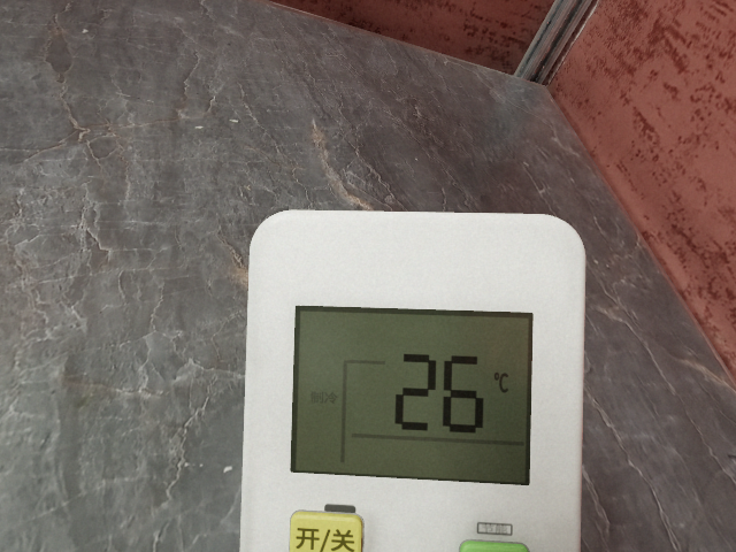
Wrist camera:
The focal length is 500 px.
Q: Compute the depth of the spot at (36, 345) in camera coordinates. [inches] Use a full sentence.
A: Along the camera's viewing axis, the spot at (36, 345) is 8.8 in out.
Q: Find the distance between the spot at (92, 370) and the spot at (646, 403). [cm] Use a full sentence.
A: The direct distance between the spot at (92, 370) and the spot at (646, 403) works out to 31.7 cm.
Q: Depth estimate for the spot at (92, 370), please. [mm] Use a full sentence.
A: The z-distance from the camera to the spot at (92, 370) is 225 mm.
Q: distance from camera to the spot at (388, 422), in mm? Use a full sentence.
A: Measured from the camera, the spot at (388, 422) is 79 mm away.
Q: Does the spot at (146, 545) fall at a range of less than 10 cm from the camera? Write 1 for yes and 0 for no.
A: 0
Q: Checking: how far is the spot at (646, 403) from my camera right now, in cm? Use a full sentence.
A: Relative to the camera, the spot at (646, 403) sits at a depth of 31.8 cm.
